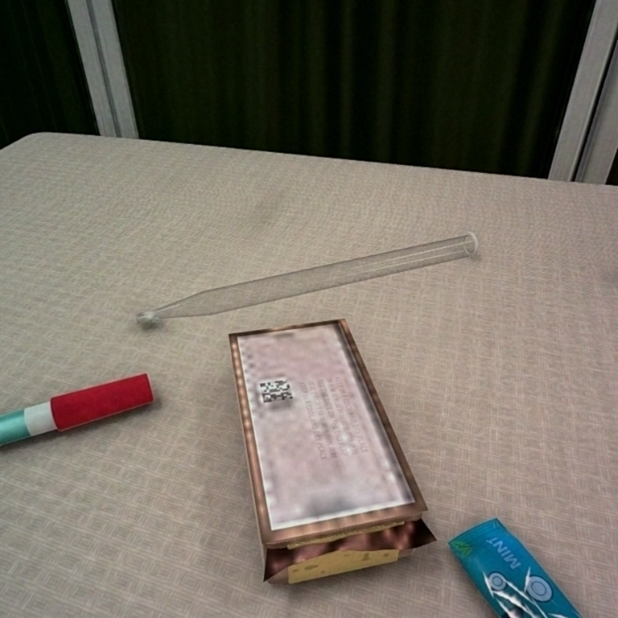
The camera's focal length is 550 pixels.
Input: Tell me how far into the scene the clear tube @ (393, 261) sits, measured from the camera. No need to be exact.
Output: 14 in
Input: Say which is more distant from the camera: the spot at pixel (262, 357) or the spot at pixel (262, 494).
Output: The spot at pixel (262, 357)
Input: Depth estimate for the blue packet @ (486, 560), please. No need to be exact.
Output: 8 in
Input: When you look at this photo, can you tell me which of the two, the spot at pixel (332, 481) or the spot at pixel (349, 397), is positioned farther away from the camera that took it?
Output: The spot at pixel (349, 397)
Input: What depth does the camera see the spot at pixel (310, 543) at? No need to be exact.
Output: 7 in
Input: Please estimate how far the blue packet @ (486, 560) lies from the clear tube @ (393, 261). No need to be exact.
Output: 8 in
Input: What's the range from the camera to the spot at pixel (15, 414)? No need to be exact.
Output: 10 in
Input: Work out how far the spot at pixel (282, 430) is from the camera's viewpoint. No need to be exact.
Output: 9 in
